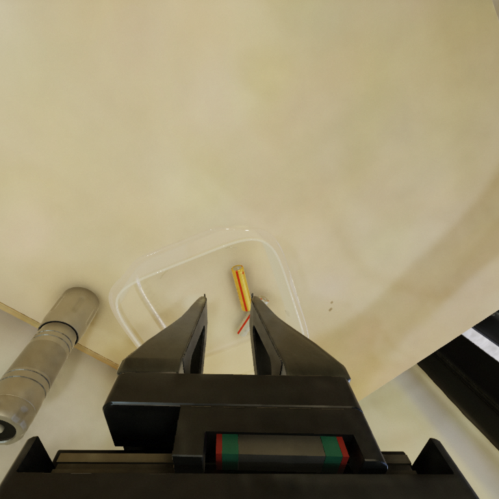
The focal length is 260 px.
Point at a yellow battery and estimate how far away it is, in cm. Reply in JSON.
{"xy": [243, 290], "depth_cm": 21.8}
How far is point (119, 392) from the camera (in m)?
0.07
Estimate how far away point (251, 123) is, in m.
0.18
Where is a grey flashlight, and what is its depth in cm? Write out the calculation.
Pixel: (60, 331)
Edges: (17, 396), (94, 293)
Size in the image = sqrt((94 - 17)^2 + (396 - 293)^2) = 129 px
True size: about 9.1 cm
Depth = focal length * true size / size in the image = 260 * 9.1 / 129 = 18.3 cm
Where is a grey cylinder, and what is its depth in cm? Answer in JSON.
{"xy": [13, 415], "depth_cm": 12.4}
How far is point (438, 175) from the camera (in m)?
0.21
